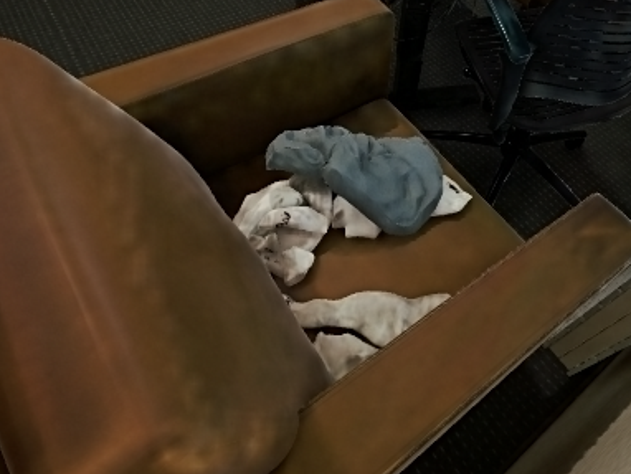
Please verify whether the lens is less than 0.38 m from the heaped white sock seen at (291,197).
no
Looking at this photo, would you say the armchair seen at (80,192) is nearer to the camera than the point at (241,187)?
yes
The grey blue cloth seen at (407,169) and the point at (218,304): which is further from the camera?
grey blue cloth seen at (407,169)
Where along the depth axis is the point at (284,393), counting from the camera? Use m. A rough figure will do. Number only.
0.53
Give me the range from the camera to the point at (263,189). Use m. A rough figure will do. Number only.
0.95
